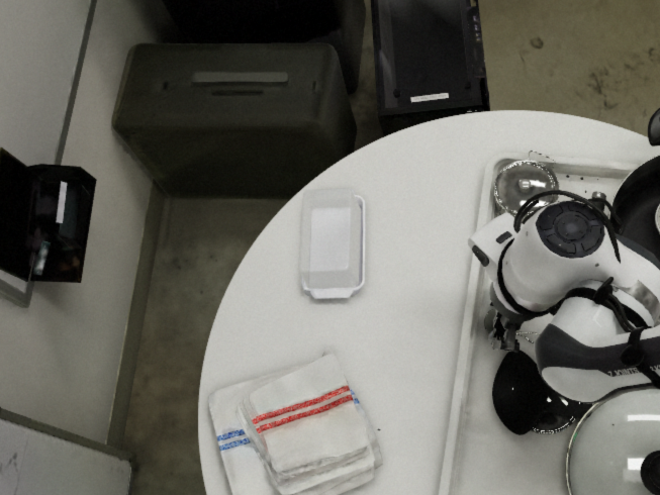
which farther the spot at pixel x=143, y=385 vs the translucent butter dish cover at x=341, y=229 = the spot at pixel x=143, y=385
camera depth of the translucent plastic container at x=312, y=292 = 4.3 ft
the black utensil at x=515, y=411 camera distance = 3.9 ft
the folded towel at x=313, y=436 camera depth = 3.9 ft
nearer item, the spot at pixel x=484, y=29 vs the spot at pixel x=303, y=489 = the spot at pixel x=303, y=489
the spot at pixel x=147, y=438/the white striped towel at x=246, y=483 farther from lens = the spot at pixel x=147, y=438
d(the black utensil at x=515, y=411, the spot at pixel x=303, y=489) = 1.0 ft
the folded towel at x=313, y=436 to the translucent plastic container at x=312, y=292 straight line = 0.7 ft
